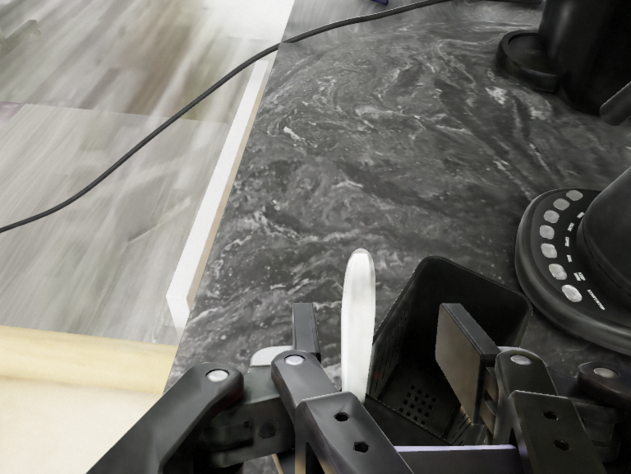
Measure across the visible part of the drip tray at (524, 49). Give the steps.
Actual size ~ 6.7 cm
Edges: (503, 74), (547, 54)
Apparent size = sqrt((547 - 503)**2 + (74 - 54)**2) = 48 px
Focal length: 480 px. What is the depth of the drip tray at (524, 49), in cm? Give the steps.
Depth = focal length * actual size / apparent size = 480 * 6.7 / 48 = 67.0 cm
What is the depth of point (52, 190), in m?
1.694
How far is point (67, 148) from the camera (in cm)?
185.5
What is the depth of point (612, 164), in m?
0.512
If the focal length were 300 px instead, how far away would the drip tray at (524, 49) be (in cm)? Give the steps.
Depth = focal length * actual size / apparent size = 300 * 6.7 / 48 = 41.9 cm
